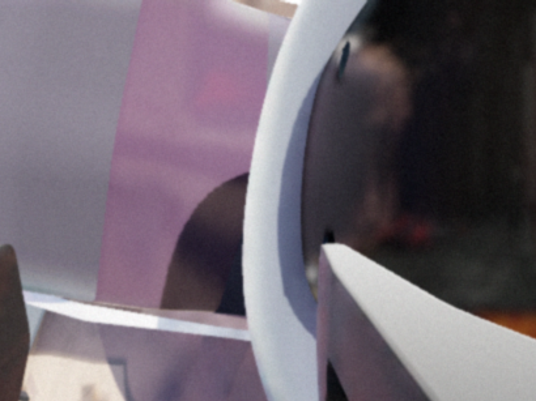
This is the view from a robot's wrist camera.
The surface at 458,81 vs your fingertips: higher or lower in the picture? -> In the picture, the surface at 458,81 appears higher than the fingertips.
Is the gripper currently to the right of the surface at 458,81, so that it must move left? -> No.
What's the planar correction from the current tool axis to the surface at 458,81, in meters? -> You'd move 0.058 meters to the right and 0.011 meters down.
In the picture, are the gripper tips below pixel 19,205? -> Yes.
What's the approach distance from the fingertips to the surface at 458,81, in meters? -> 0.109 meters along the approach axis.
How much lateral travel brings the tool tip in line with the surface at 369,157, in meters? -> Just about 0.042 meters to the right.
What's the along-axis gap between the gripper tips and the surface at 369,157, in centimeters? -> Roughly 14.0 centimeters ahead of the tips.
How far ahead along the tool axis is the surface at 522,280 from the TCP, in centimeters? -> Approx. 6.4 centimeters.
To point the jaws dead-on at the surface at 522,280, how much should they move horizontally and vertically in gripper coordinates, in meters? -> The sideways and vertical offset from the gripper's axis to the surface at 522,280 is 0.066 meters to the right and 0.039 meters down.
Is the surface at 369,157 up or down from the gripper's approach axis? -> The gripper should go down.
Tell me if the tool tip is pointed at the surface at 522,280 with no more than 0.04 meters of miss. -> No.
